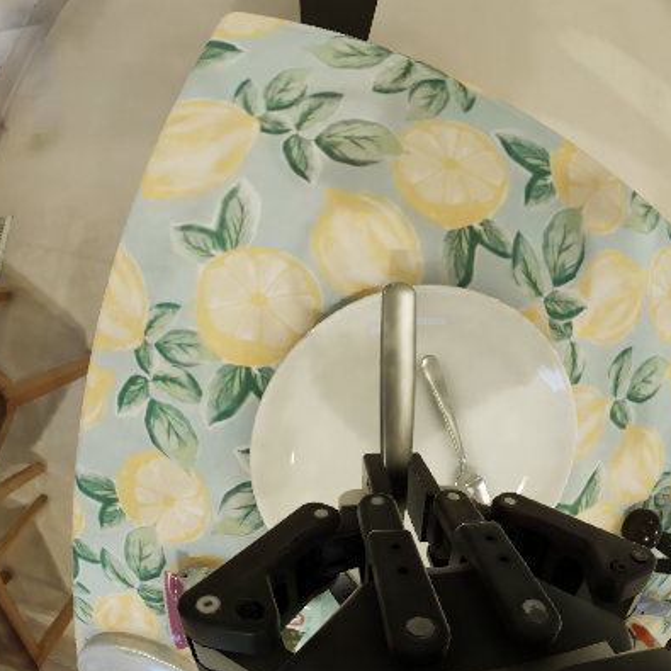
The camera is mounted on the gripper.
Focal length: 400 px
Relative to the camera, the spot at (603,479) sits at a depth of 27.4 centimetres.
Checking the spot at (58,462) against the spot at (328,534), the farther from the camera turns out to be the spot at (58,462).
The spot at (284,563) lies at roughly 8.9 centimetres from the camera.
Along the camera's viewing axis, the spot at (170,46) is 88.1 centimetres out.
